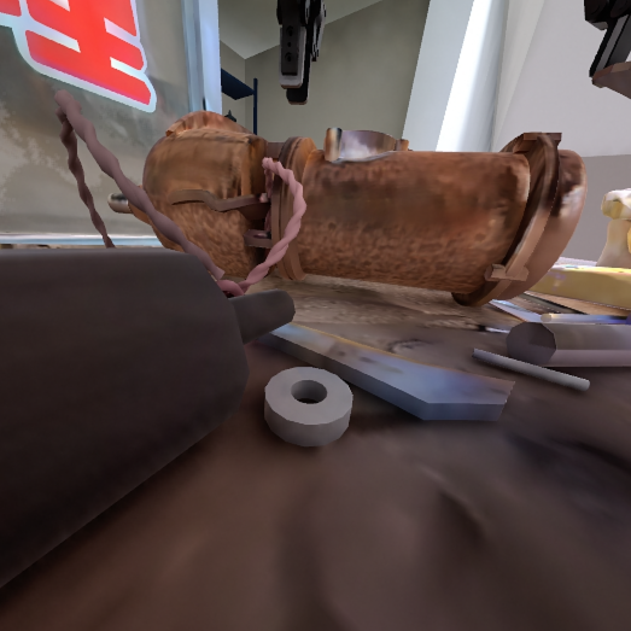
**Determine whether the large washer @ [322, 390] or the point at [397, 257] is closer to the camera.
Options: the large washer @ [322, 390] | the point at [397, 257]**
the large washer @ [322, 390]

**So which is further, the bent flat metal bar @ [469, 396] or the thin grey rod @ [515, 366]?
Options: the thin grey rod | the bent flat metal bar**
the thin grey rod

**In this photo, does the point at [229, 216] lie less than 300 mm from the point the shot was taken from?
Options: No | Yes**
Yes

**What's nearer the camera in this picture, the point at [326, 385] or the point at [608, 334]?
Options: the point at [326, 385] | the point at [608, 334]**
the point at [326, 385]

**How much farther from the camera is the point at [363, 133] than the point at [475, 377]?
Options: 219 mm | 106 mm**
106 mm

**Pick the farther one: the point at [561, 294] or the pink rope @ [164, 226].
Options: the pink rope @ [164, 226] | the point at [561, 294]**
the point at [561, 294]

